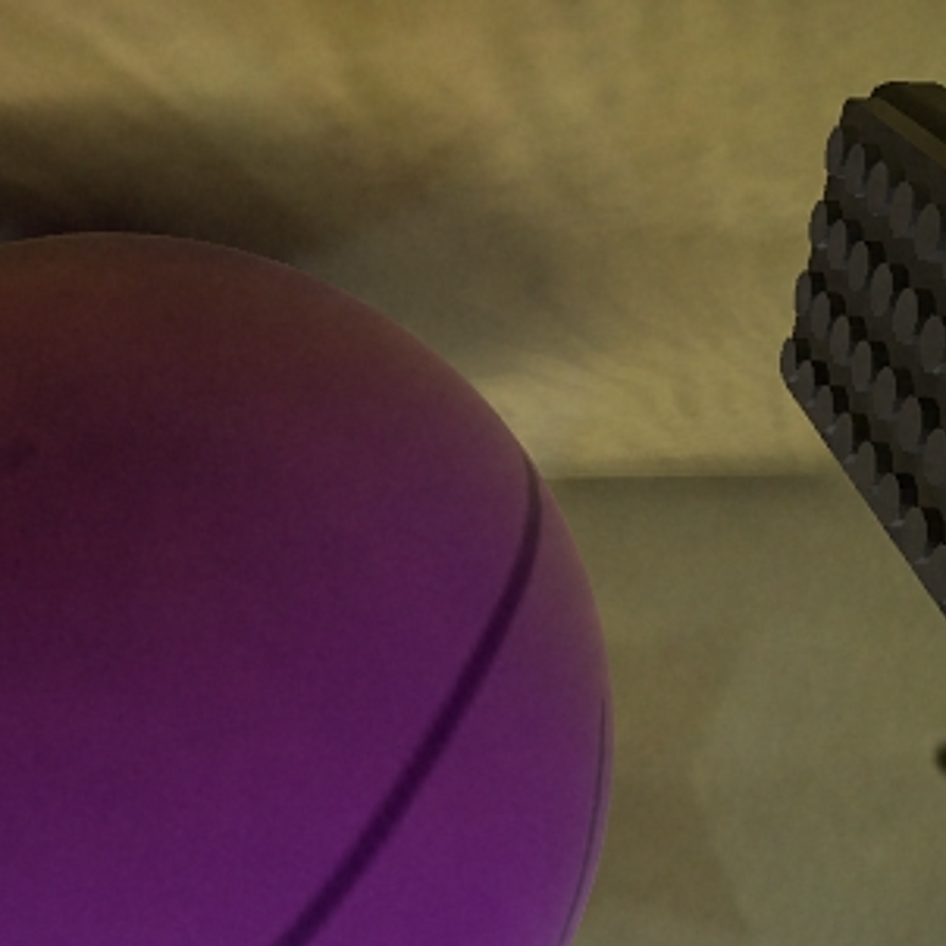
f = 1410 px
* **pixel <834, 581> L-R distance from jaws (millimetres; use signs: + is left):** -133
* **pixel <45, 427> lateral offset from the fingertips (millimetres; count left as positive):** +24
* **pixel <834, 581> forward distance from tips along the gripper's pointing direction (millimetres):** 189
* **pixel <45, 427> offset from the jaw tips along pointing direction (millimetres):** 17
